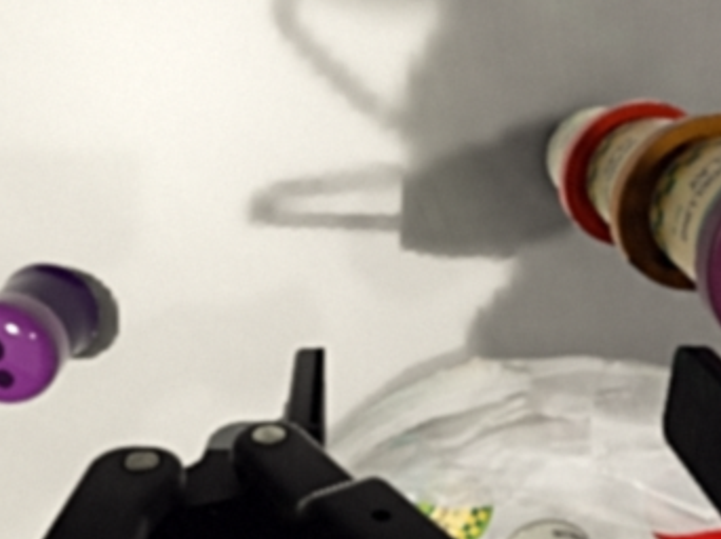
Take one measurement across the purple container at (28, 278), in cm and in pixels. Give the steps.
Actual size ~ 4.4 cm
Edges: (22, 267), (94, 338)
Size in pixels = sqrt((94 - 22)**2 + (338 - 267)**2) = 101 px
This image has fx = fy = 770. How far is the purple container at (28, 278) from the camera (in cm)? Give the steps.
Depth = focal length * actual size / size in pixels = 770 * 4.4 / 101 = 33.5 cm
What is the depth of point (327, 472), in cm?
10.8
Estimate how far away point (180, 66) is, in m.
0.32
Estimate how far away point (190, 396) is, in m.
0.37
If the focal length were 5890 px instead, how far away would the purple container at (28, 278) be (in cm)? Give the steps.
Depth = focal length * actual size / size in pixels = 5890 * 4.4 / 101 = 256.6 cm
